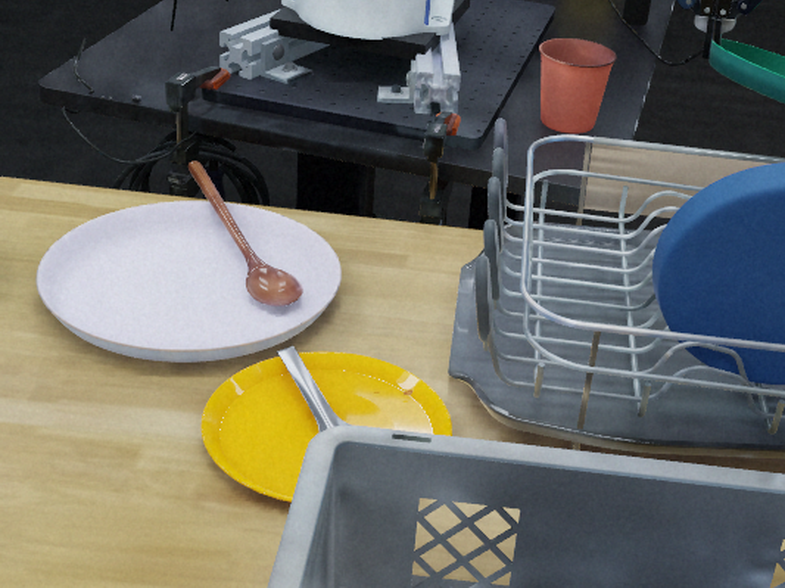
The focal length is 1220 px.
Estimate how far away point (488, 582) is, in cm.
72.4
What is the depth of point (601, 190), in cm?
110.5
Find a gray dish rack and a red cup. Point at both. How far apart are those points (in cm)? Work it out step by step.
Gray dish rack: at (564, 352), depth ≈ 95.7 cm
Red cup: at (581, 90), depth ≈ 123.7 cm
Difference across the image ≈ 25.4 cm
Depth difference = 123.7 - 95.7 = 28.0 cm
Straight-line distance = √(difference across the image² + depth difference²) = √(25.4² + 28.0²) = 37.8 cm
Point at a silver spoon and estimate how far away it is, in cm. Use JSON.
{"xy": [292, 360], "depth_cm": 91.1}
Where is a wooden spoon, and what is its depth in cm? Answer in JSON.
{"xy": [270, 285], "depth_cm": 103.2}
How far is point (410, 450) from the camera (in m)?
0.68
